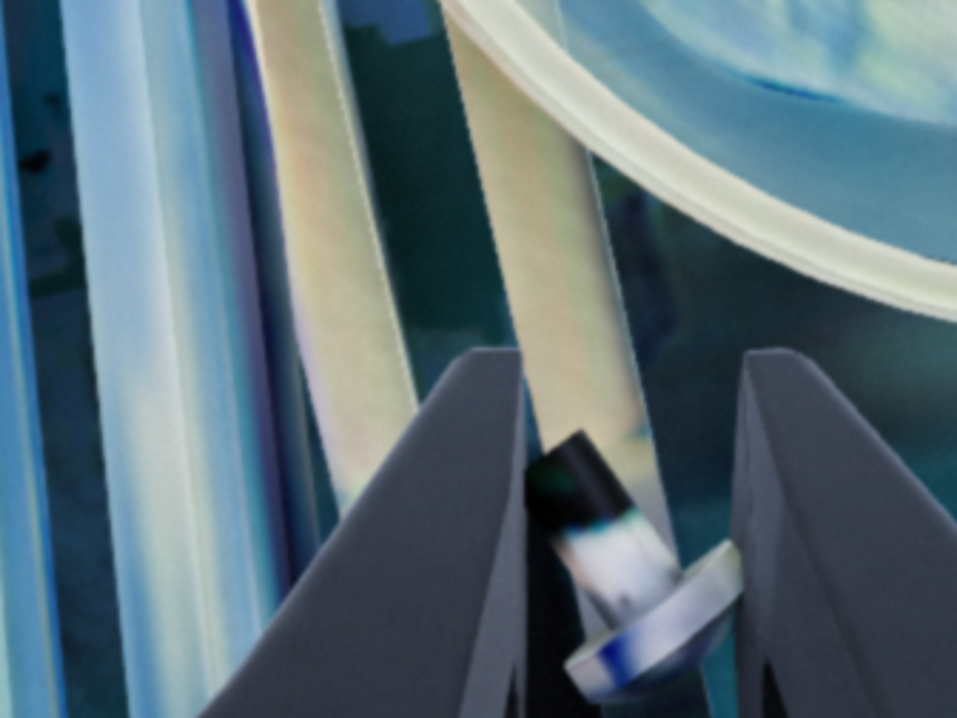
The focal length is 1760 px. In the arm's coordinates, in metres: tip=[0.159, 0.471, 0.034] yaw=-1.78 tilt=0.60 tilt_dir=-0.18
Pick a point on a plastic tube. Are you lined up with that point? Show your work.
Plastic tube: at (180, 565)
Going straight down, the gripper lands at: (615, 304)
Error right in the image ≈ -0.037 m
Error up in the image ≈ -0.019 m
Image right, in the arm's axes = (cos(yaw), sin(yaw)) = (cos(-1.78), sin(-1.78)) = (-0.208, -0.978)
Image up, in the arm's axes = (-sin(yaw), cos(yaw)) = (0.978, -0.208)
Move = error right * image right + error up * image up = -0.037 * (-0.208, -0.978) + (-0.019) * (0.978, -0.208) = (-0.011, 0.040) m
Goal = tip + move = (0.159, 0.471) + (-0.011, 0.040) = (0.148, 0.511) m
Length of the move = sqrt((-0.011)^2 + 0.040^2) = 0.041 m
Lined up (within 0.02 m)? 0.041 >= 0.02, so no
